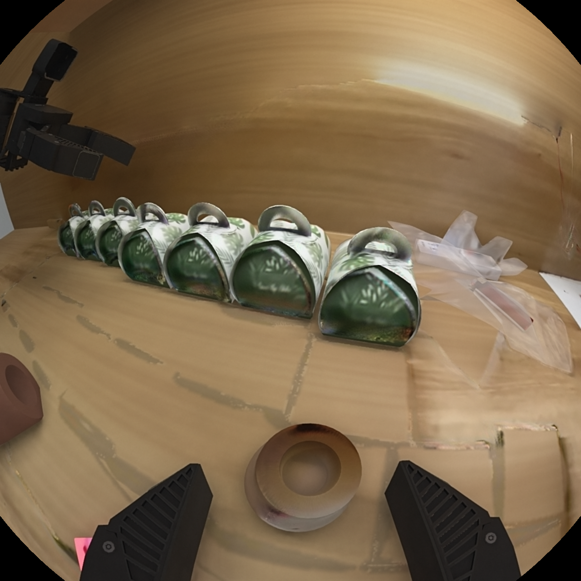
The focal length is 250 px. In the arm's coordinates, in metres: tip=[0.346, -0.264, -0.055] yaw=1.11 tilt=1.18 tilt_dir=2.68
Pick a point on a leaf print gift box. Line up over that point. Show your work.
Leaf print gift box: pixel (198, 249)
Spot straight below the gripper: (298, 475)
Gap right in the picture ~ -0.082 m
Gap up in the picture ~ 0.156 m
Picture right, in the arm's axes = (cos(yaw), sin(yaw)) = (cos(1.11), sin(1.11)) = (0.445, 0.896)
Picture up, in the arm's axes = (-sin(yaw), cos(yaw)) = (-0.896, 0.445)
Move = gap right * picture right + gap up * picture up = -0.082 * (0.445, 0.896) + 0.156 * (-0.896, 0.445) = (-0.176, -0.004) m
New position = tip + move = (0.346, -0.264) + (-0.176, -0.004) = (0.170, -0.268) m
Length of the move = sqrt((-0.176)**2 + (-0.004)**2) = 0.176 m
Lined up already (within 0.02 m)? 0.176 >= 0.02, so no
